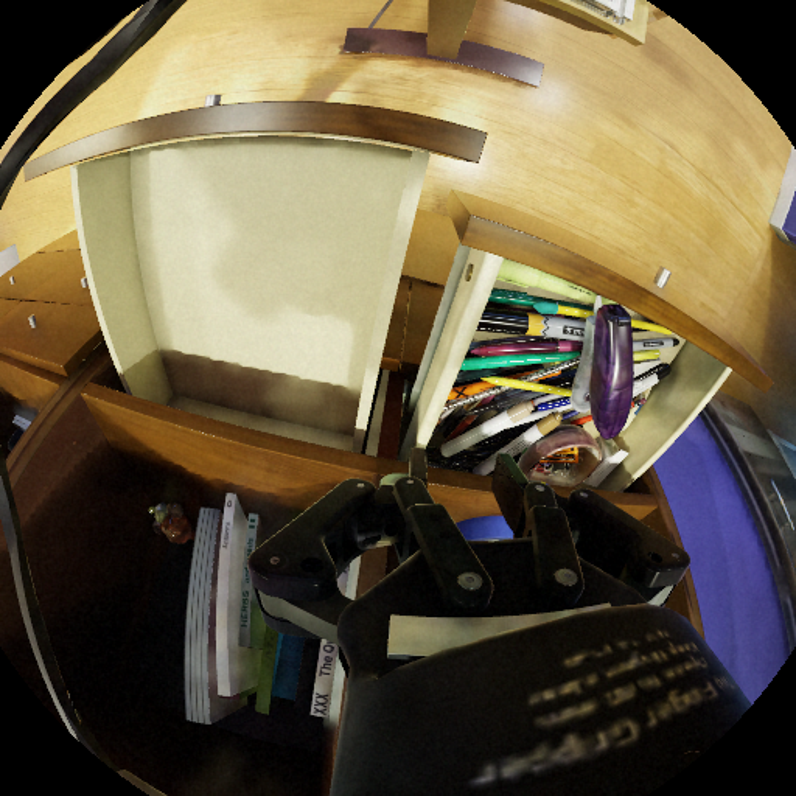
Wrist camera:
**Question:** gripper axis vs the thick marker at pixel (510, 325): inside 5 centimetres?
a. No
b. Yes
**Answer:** a. No

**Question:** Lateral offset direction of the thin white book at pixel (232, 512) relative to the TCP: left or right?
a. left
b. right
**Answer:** a. left

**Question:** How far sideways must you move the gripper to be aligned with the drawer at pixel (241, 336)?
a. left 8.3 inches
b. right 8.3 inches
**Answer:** a. left 8.3 inches

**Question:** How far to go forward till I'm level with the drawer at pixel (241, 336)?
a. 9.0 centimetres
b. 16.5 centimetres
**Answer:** b. 16.5 centimetres

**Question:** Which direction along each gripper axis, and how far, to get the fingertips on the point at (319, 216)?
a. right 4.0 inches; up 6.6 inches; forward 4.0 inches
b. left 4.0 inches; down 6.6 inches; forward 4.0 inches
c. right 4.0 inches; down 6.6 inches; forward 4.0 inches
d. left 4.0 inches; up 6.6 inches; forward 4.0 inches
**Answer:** d. left 4.0 inches; up 6.6 inches; forward 4.0 inches

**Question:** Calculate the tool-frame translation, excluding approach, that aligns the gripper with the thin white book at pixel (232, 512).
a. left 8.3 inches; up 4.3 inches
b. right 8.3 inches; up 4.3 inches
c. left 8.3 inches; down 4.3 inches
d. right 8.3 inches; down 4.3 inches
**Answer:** c. left 8.3 inches; down 4.3 inches

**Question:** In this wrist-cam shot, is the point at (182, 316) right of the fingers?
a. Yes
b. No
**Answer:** b. No

